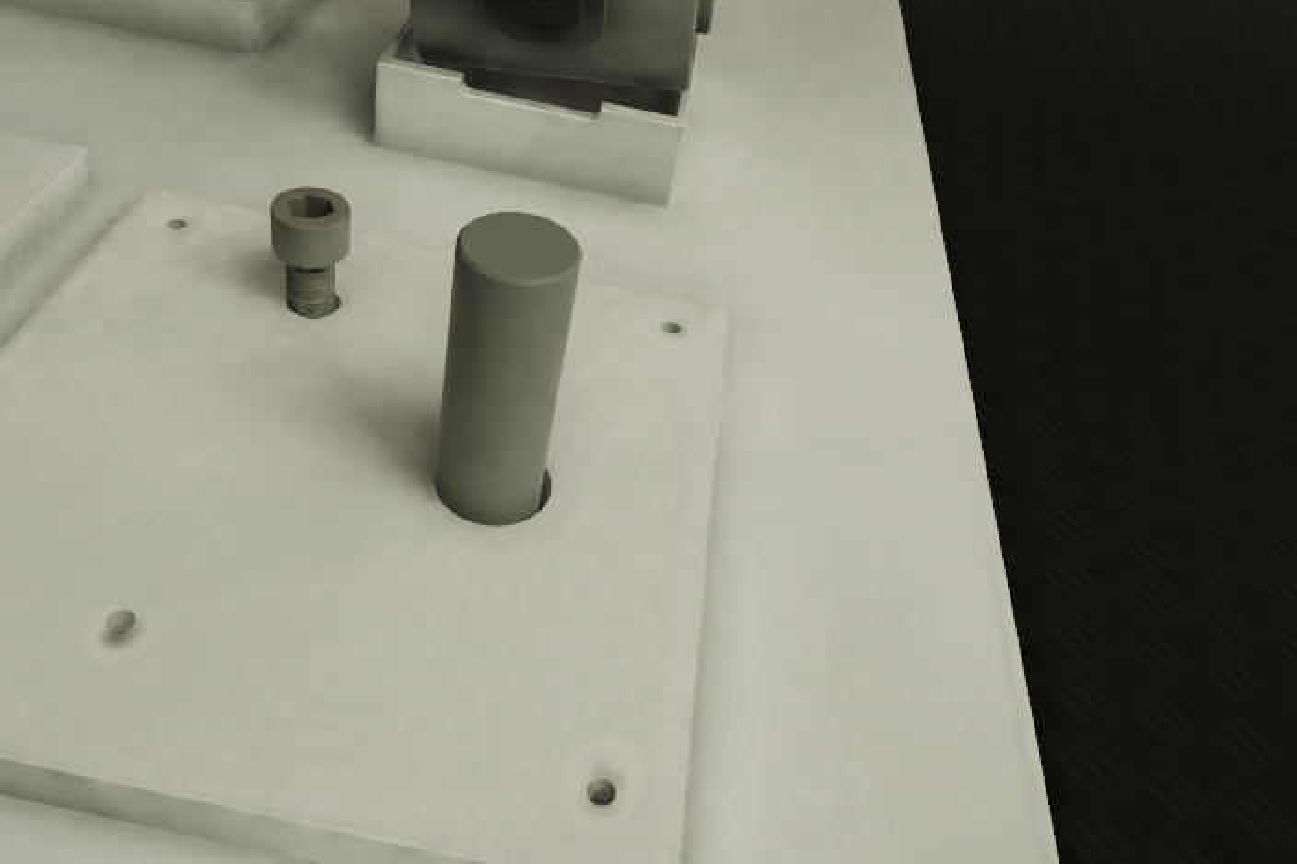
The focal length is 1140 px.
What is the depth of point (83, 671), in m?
0.133
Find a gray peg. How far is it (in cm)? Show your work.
Location: (490, 408)
Edges: (446, 359), (559, 378)
Apparent size = √((559 - 446)² + (378 - 359)²) = 115 px
True size ≈ 1.5 cm
Depth = focal length · true size / apparent size = 1140 · 1.5 / 115 = 14.9 cm
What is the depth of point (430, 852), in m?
0.123
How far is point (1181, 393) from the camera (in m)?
0.237
